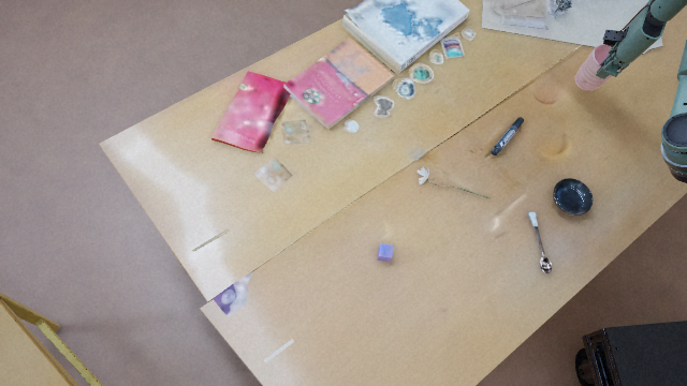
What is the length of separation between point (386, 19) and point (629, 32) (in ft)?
1.86

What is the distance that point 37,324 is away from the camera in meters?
1.59

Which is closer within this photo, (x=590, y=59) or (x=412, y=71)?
(x=590, y=59)

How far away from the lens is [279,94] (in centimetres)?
130.2

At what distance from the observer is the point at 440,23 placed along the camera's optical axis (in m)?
1.41

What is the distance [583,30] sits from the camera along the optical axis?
1.49m

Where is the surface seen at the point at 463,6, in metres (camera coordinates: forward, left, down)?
(1.444, -0.319, -0.497)

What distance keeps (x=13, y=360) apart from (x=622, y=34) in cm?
153.1

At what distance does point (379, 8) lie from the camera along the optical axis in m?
1.41

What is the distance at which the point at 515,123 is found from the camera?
1.32 m

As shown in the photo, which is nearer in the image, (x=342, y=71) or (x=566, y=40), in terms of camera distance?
(x=342, y=71)

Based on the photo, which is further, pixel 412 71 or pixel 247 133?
pixel 412 71

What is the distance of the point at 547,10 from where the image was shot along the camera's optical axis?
4.934 feet

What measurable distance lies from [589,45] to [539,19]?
0.498ft

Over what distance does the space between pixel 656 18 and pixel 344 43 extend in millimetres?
687

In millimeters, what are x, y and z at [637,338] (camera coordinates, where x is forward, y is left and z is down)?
(1523, -826, 409)

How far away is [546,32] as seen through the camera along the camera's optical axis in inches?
58.04
